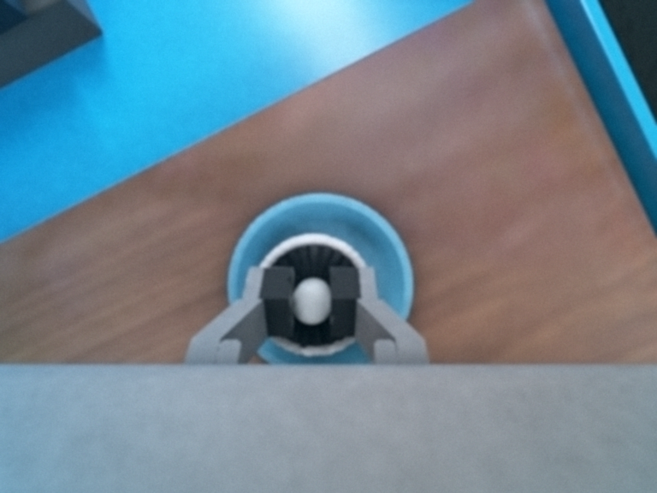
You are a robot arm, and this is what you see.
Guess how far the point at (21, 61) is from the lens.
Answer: I'd say 212mm.
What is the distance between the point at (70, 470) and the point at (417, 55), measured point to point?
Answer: Roughly 183mm.
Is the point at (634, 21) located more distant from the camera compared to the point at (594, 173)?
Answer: Yes
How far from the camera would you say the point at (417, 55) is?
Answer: It's roughly 185mm from the lens.
